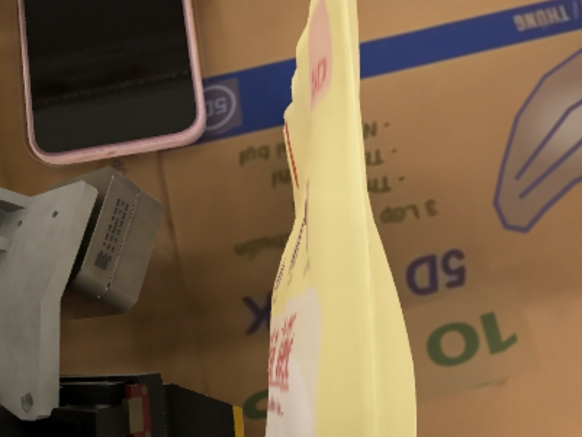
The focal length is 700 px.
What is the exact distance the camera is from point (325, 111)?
0.568ft

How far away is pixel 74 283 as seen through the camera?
0.20 m

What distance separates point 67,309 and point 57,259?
0.110 ft

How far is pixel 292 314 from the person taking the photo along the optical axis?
0.18 metres

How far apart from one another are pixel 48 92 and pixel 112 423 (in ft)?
0.60

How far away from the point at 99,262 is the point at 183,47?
14.3 centimetres

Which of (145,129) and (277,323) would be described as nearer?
(277,323)

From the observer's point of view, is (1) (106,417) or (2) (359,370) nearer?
(2) (359,370)

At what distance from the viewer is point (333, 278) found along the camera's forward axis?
6.17 inches

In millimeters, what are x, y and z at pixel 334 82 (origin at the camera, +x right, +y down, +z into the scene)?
(11, -33, 170)

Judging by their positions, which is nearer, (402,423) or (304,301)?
(402,423)

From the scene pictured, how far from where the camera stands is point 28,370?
19.0 centimetres

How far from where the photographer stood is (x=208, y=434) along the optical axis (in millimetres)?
229

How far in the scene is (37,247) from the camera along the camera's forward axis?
20.5cm

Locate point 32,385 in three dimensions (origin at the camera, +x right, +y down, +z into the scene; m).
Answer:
(-0.071, 0.046, 0.188)

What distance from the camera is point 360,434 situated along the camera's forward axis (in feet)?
0.48

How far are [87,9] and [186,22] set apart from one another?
0.05m
